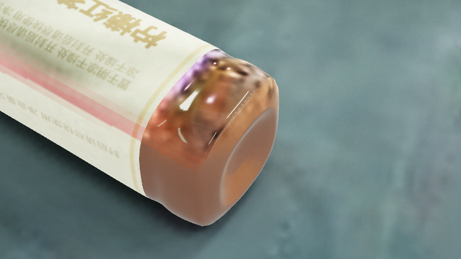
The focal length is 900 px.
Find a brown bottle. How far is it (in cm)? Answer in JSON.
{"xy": [141, 135], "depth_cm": 33.4}
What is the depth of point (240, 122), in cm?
33.2
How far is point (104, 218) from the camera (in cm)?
37.4
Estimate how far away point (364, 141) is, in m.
0.392
